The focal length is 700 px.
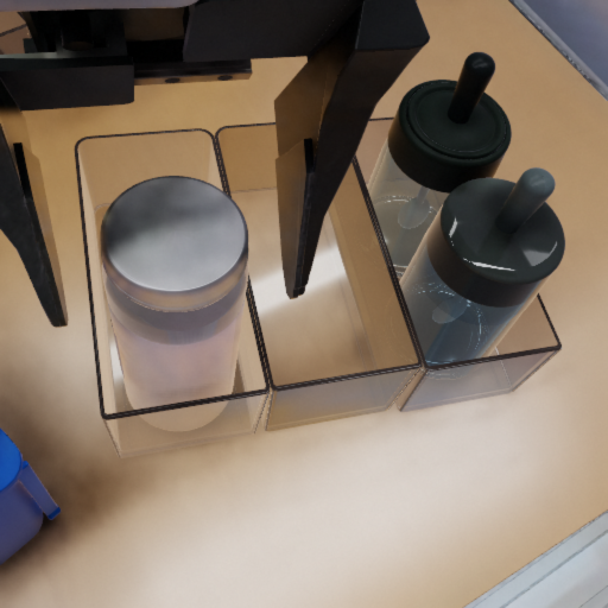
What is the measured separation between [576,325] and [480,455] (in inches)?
4.64

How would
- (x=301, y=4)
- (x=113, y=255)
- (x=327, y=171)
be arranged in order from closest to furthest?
(x=301, y=4), (x=327, y=171), (x=113, y=255)

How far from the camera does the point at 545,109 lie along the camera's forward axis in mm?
551

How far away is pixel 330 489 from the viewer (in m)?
0.377

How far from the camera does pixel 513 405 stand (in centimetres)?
41.7

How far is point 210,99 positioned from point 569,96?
0.944 feet

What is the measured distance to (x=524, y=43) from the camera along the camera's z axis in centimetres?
58.8

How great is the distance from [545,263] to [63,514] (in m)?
0.267

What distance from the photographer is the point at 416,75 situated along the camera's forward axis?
549 millimetres

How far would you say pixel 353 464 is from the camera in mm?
385

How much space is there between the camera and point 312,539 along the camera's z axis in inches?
14.26

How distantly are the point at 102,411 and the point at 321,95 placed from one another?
7.03 inches

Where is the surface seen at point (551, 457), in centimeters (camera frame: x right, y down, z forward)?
(14.3, 8.9, 40.4)

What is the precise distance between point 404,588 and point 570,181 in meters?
0.320

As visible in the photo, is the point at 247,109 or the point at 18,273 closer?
the point at 18,273

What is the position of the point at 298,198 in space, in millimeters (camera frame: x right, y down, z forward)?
(-2, -37, 247)

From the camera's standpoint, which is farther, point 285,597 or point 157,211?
point 285,597

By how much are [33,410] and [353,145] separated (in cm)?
24.4

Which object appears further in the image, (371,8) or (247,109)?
(247,109)

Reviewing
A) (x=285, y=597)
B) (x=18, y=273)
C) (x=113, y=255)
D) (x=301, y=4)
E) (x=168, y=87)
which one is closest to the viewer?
(x=301, y=4)

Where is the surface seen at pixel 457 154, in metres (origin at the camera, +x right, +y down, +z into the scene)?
(0.078, -0.076, 0.354)

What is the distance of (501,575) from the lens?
36.7 cm

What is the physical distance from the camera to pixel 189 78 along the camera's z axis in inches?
10.29
